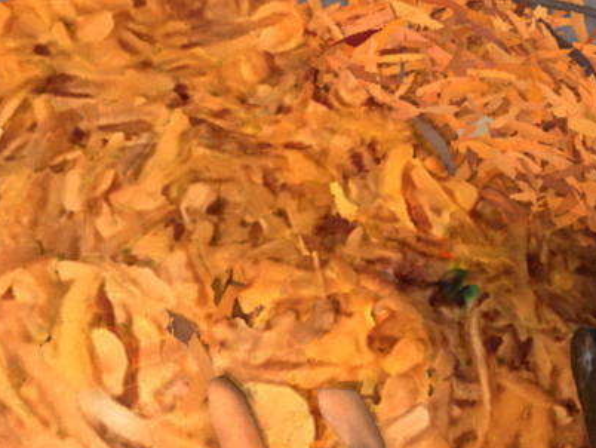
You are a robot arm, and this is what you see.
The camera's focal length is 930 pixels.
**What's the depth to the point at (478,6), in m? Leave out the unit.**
0.755

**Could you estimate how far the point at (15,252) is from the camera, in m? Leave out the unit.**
0.491

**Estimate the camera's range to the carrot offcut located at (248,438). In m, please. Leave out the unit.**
0.440

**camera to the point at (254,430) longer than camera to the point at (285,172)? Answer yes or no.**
no

